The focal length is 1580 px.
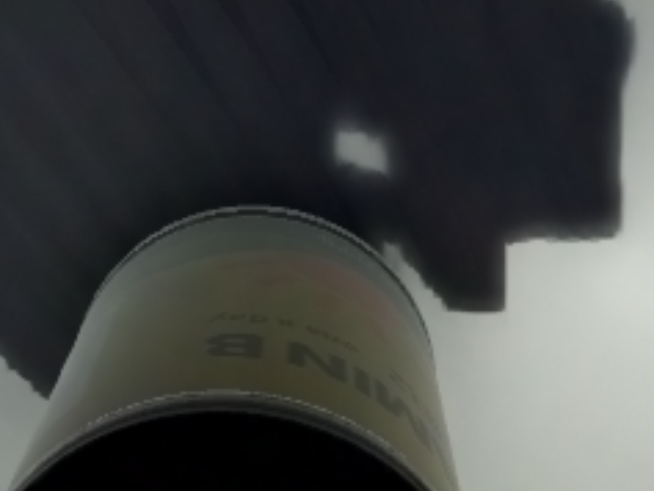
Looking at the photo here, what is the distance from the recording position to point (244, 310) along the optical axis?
168 mm

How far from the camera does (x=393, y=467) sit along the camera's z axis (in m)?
0.141

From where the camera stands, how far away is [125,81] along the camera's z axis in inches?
8.40

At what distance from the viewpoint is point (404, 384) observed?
16.9 centimetres

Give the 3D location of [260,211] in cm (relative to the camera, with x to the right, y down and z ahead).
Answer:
(-0.9, -0.5, 21.0)

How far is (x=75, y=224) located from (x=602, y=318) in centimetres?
7.5

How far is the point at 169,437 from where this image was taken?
0.455 feet

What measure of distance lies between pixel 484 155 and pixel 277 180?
2.9 centimetres

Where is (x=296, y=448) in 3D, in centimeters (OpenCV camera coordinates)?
(-0.3, 1.8, 13.9)

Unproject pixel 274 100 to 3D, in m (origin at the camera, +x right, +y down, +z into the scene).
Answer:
(-0.007, -0.020, 0.214)

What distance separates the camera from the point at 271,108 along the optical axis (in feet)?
0.703

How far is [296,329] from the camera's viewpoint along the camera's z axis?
165 mm

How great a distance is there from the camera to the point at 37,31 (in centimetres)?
21.2

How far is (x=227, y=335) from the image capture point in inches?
6.31
